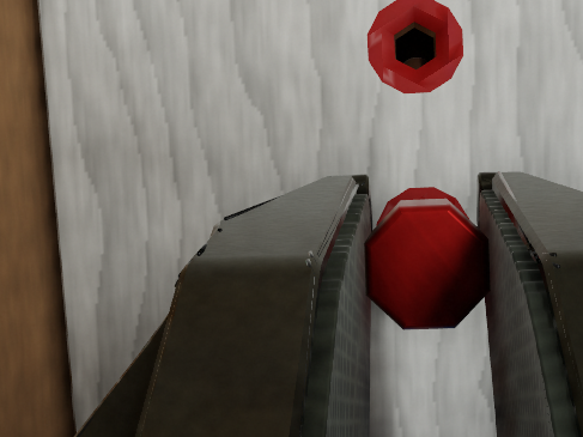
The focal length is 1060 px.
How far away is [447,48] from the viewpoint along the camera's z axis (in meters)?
0.110

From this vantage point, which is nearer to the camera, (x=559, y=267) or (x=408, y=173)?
(x=559, y=267)

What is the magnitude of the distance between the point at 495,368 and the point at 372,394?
0.139 ft

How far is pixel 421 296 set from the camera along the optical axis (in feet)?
0.247

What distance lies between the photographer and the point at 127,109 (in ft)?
0.377

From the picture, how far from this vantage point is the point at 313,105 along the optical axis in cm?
11.2

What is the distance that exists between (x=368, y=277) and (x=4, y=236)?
0.046 meters

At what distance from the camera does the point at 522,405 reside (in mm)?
57

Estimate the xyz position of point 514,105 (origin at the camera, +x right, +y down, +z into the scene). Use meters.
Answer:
(0.023, -0.012, 0.110)

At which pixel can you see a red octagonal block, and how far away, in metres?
(436, 279), 0.075 metres

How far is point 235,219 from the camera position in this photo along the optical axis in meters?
0.068

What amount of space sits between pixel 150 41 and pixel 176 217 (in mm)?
19

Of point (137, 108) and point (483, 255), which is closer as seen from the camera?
point (483, 255)

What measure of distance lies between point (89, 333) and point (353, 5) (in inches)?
1.81

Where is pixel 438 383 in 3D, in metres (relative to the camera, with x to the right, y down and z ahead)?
(0.016, 0.018, 0.114)

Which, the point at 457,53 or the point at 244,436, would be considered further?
the point at 457,53

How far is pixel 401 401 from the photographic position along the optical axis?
0.115 meters

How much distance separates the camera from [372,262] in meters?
0.076
